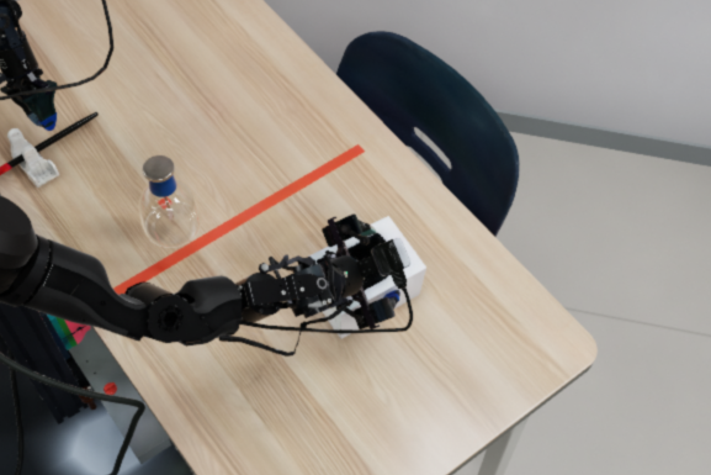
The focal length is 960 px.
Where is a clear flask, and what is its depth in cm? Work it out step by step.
Position in the image: (174, 210)
Endpoints: (140, 221), (199, 209)
Apparent span = √((199 - 140)² + (221 - 209)²) = 60 px
True span ≈ 9.2 cm
Distance = focal length · true span / apparent span = 960 · 9.2 / 60 = 147.2 cm
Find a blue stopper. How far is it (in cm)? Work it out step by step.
Position in the image: (163, 180)
Endpoints: (157, 155), (162, 197)
Apparent span = √((162 - 157)² + (197 - 155)²) = 42 px
True span ≈ 6.3 cm
Distance = focal length · true span / apparent span = 960 · 6.3 / 42 = 144.0 cm
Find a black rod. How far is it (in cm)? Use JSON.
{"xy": [53, 138], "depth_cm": 162.7}
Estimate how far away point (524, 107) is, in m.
2.521
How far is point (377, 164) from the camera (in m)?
1.640
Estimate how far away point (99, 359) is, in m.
1.654
